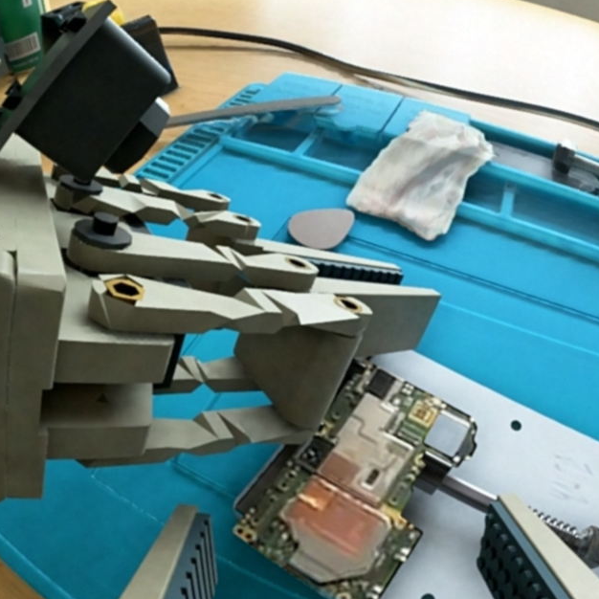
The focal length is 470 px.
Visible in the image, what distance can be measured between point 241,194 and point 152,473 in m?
0.138

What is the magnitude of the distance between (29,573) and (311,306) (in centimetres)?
12.0

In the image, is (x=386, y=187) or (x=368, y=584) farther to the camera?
(x=386, y=187)

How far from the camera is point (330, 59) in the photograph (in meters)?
0.332

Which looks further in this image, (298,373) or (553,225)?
(553,225)

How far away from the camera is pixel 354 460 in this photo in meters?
0.120

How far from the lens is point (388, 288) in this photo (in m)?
0.131

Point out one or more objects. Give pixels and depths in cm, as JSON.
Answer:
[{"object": "pry pick", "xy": [329, 231], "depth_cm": 20.4}, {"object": "white cloth", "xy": [400, 175], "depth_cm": 22.0}, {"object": "black cable", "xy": [336, 62], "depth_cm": 32.9}, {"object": "phone motherboard", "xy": [303, 523], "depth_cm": 10.9}]

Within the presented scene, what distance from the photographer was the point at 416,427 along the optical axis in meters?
0.127

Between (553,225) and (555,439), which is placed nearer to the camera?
(555,439)

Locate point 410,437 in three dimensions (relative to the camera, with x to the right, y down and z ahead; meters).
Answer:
(0.030, 0.039, 0.125)

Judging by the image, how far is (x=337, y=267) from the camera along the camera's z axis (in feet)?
0.448

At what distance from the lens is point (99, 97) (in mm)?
65

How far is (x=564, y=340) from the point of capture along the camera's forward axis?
6.66 inches

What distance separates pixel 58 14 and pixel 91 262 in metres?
0.335

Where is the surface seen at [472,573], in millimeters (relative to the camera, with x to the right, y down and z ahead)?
(47, 78, 112)

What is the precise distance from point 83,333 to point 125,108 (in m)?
0.037

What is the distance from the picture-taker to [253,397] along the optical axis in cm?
15.6
